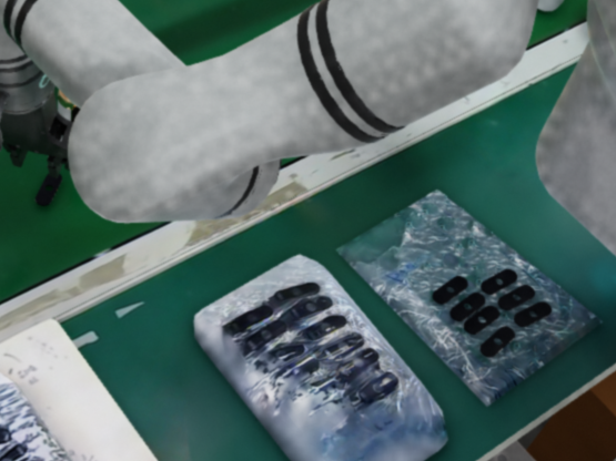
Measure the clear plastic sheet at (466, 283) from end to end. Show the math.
Real size ≈ 20.0 cm
Edge pixels: (398, 212), (544, 364)
Size in the image = √((544 − 398)² + (364 − 212)²) = 211 px
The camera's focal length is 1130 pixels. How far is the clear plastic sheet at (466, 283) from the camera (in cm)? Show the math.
Depth = focal length × real size ÷ size in the image = 1130 × 20.0 ÷ 211 = 107.1 cm
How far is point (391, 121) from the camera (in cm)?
50.8
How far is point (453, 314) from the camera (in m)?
1.032
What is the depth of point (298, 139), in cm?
51.7
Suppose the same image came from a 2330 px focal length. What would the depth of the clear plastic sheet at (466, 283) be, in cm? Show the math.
Depth = focal length × real size ÷ size in the image = 2330 × 20.0 ÷ 211 = 220.9 cm
